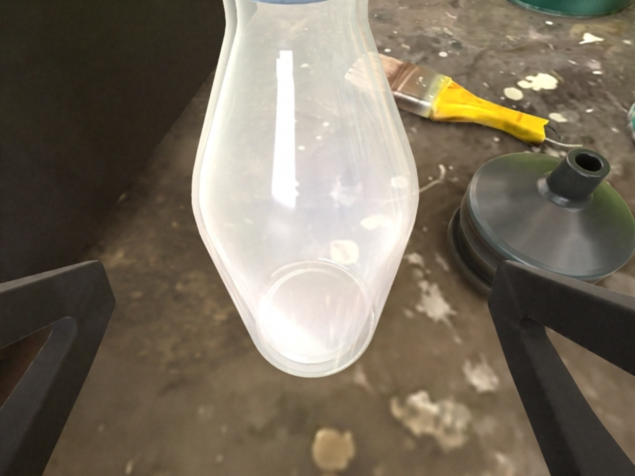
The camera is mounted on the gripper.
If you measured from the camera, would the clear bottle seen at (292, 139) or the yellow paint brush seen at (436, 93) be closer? clear bottle
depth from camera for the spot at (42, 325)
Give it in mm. 71
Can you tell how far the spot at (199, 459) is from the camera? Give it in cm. 16.7
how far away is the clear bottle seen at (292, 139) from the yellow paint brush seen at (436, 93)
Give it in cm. 26.8
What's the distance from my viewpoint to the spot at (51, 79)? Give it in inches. 6.3
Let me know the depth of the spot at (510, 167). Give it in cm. 19.5
